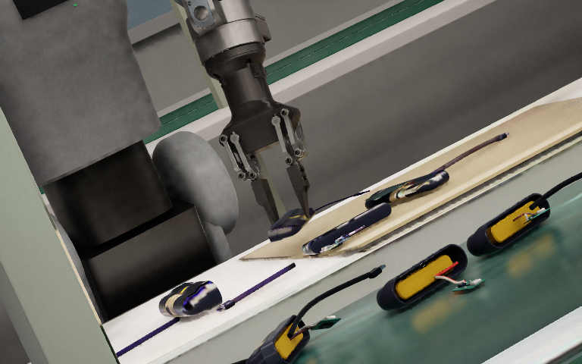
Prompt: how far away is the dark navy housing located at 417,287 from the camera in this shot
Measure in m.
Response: 1.77

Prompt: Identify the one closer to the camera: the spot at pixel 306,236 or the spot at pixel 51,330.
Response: spot at pixel 51,330

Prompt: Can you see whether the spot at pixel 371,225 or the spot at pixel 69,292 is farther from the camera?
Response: spot at pixel 371,225

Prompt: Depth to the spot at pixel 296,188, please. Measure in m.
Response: 2.12

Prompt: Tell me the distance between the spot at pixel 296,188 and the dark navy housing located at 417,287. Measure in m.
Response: 0.38

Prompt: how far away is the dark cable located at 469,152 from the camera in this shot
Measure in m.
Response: 2.22

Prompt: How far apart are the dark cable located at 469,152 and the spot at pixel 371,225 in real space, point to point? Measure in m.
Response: 0.20

